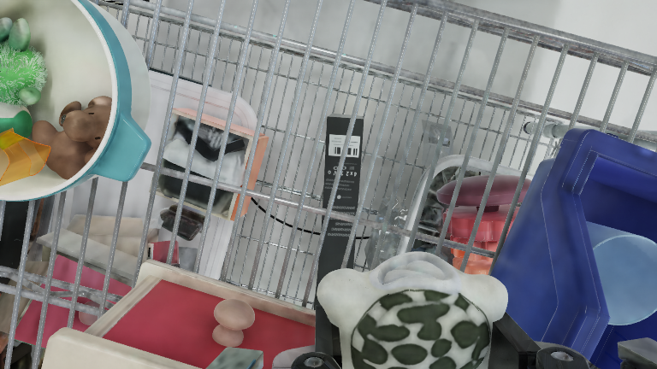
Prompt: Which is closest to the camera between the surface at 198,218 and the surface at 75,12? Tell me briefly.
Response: Should be the surface at 75,12.

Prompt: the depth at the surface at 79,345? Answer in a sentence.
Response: The camera is 210 mm from the surface at 79,345.

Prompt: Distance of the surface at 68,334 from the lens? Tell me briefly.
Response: Estimated at 213 mm.

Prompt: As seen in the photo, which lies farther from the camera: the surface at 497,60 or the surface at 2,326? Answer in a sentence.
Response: That's the surface at 2,326.

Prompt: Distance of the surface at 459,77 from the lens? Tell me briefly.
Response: Around 295 mm.

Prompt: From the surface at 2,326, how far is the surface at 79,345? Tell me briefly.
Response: Close to 384 mm.

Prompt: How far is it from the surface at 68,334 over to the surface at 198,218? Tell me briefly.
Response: Somewhere around 504 mm.

